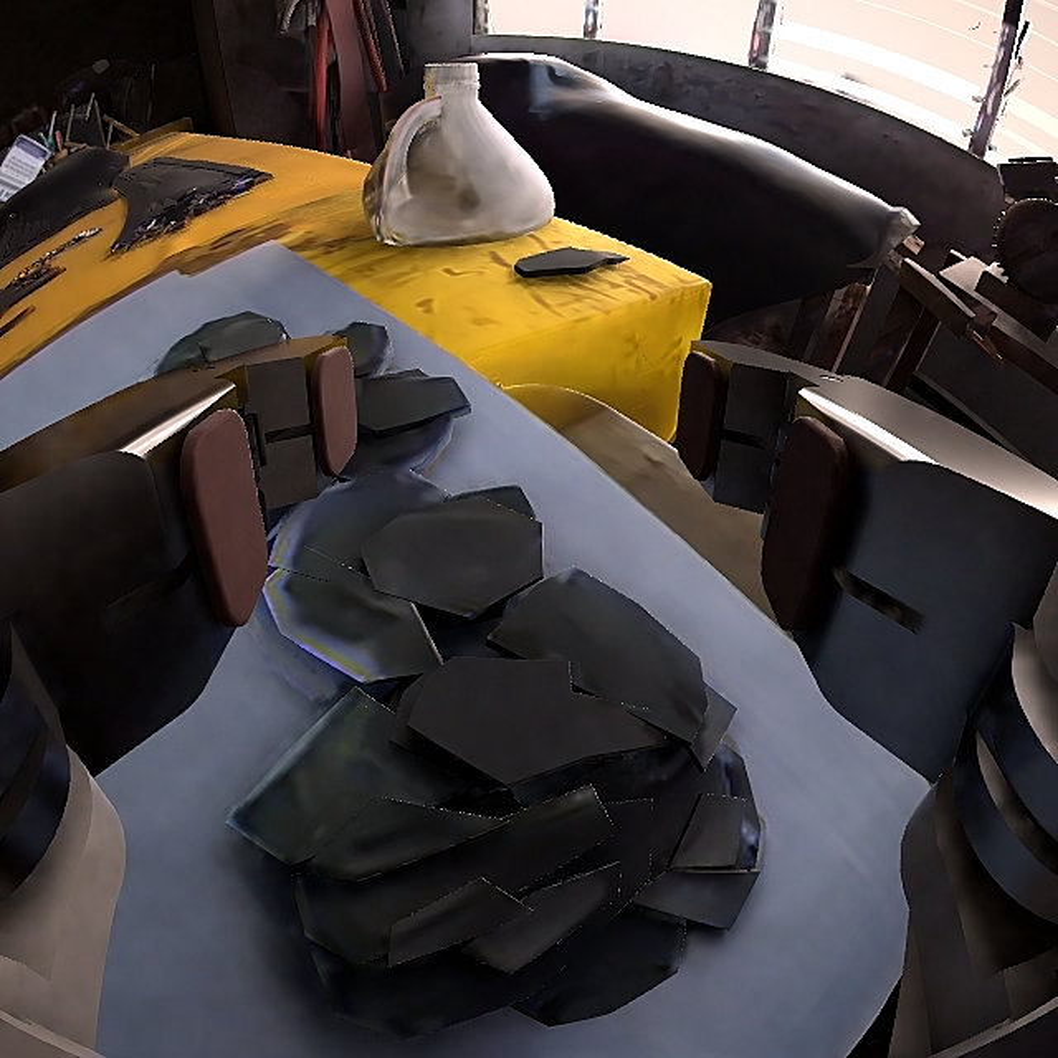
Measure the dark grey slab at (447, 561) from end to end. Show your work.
Real size ≈ 5.7 cm
Edge pixels: (369, 574), (543, 547)
Size in pixels = √((543 - 369)² + (574 - 547)²) = 176 px
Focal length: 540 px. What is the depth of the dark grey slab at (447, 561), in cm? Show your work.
Distance = focal length · real size / size in pixels = 540 · 5.7 / 176 = 17.5 cm
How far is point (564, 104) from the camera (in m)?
0.917
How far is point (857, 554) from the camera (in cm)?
5.6
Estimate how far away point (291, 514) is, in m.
0.183
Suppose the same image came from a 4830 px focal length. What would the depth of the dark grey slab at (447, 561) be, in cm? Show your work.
Distance = focal length · real size / size in pixels = 4830 · 5.7 / 176 = 156.4 cm
